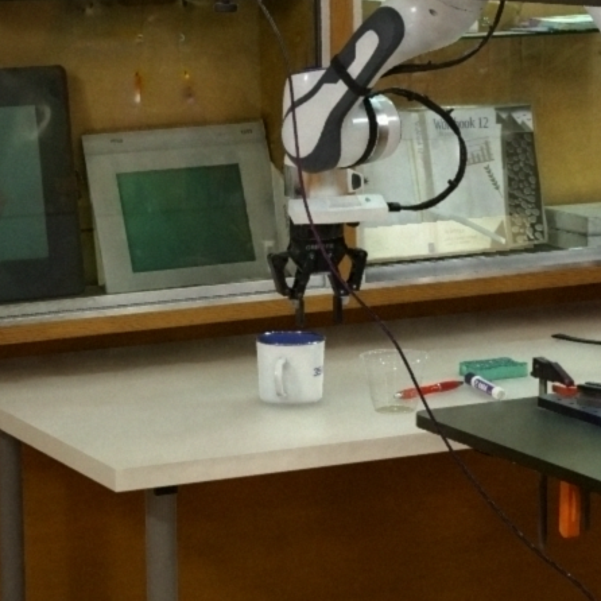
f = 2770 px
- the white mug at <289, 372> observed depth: 12.5 ft
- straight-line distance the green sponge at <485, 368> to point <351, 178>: 1.2 ft
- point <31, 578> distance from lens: 14.1 ft
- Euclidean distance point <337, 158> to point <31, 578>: 3.3 ft
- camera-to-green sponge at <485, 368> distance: 13.0 ft
